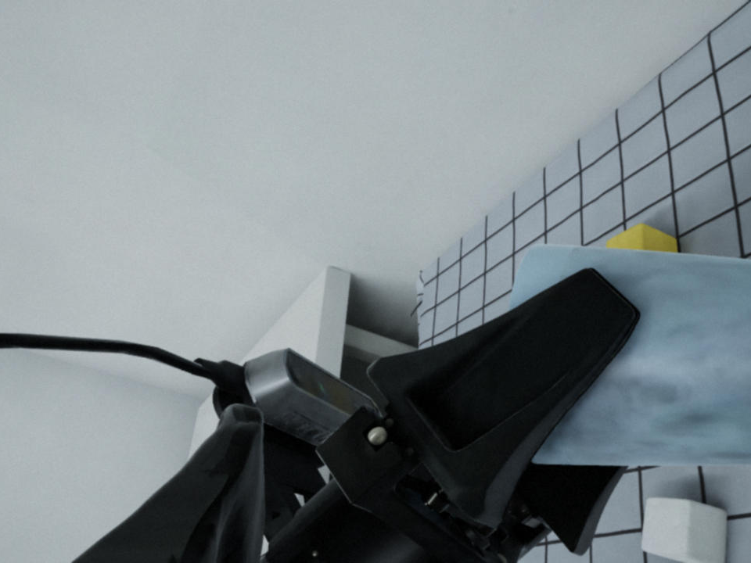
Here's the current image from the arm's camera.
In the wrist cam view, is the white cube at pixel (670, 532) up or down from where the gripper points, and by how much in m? 0.213m down
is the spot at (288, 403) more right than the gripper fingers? No
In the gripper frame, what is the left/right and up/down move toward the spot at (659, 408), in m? 0.049m to the right; 0.038m down
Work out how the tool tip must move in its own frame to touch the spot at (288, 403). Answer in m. 0.061m to the left; 0.074m down; 0.147m forward
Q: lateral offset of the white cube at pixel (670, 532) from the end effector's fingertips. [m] 0.147m to the right
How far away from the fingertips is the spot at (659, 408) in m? 0.107m
